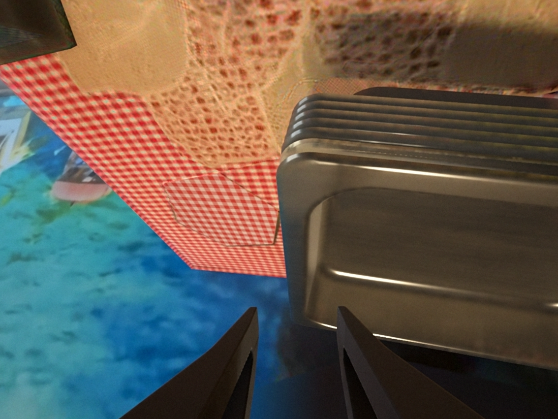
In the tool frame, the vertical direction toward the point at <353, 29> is up.
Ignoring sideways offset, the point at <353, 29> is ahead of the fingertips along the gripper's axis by 0.10 meters.
